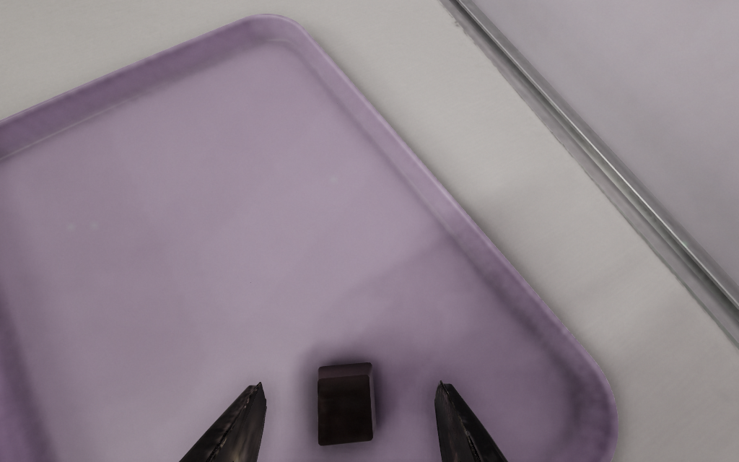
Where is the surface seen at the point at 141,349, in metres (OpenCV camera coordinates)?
(-0.108, 0.056, 0.123)

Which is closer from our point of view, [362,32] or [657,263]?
[657,263]

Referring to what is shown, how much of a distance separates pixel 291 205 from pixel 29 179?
5.81 inches

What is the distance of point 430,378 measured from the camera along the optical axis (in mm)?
124

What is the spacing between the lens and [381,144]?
0.523 feet

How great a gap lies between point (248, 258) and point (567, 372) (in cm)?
16.9

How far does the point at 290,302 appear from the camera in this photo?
0.132 meters

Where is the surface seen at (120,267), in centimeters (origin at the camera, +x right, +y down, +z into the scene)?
(-12.8, 1.9, 13.4)

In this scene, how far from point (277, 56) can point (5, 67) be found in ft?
0.584

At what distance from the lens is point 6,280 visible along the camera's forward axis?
0.427 ft

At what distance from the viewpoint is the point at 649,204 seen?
179mm

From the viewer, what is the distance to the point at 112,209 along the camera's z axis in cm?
14.3

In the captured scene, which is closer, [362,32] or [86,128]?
[86,128]

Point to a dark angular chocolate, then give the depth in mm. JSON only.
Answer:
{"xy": [353, 411], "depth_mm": 104}

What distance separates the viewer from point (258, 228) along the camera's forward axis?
5.62 inches

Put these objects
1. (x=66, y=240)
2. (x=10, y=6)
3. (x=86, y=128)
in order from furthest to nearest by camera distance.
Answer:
(x=10, y=6) > (x=86, y=128) > (x=66, y=240)

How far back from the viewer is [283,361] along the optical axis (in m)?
0.124

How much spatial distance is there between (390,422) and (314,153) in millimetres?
146
